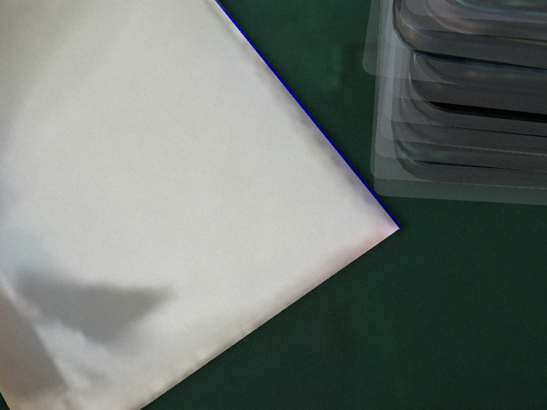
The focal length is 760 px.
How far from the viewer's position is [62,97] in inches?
8.58

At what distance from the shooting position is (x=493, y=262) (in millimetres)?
193

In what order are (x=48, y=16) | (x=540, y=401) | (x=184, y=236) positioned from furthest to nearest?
(x=48, y=16) → (x=184, y=236) → (x=540, y=401)

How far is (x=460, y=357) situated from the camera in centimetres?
18.5

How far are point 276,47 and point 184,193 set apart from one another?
51mm

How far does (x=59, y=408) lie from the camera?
18.5 cm

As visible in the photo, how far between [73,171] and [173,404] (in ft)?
0.23

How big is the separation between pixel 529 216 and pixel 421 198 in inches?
1.11

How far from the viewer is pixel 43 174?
0.689 ft

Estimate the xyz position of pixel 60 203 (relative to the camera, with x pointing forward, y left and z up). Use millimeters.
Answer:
(207, 57, 0)

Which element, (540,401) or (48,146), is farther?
(48,146)

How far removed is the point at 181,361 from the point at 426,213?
7.3cm

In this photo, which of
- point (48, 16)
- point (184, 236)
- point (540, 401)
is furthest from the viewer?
point (48, 16)

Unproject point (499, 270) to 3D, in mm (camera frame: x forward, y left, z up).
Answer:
(192, -57, -17)

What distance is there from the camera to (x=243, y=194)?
0.666 feet

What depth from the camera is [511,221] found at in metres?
0.20

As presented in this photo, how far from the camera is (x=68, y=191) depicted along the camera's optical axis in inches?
8.17

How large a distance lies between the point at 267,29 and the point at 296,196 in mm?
54

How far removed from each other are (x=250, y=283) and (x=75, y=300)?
0.04m

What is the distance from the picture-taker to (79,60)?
0.727 ft

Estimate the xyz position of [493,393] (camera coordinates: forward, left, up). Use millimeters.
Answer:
(182, -53, -45)

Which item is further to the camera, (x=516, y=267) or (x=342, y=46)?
(x=342, y=46)
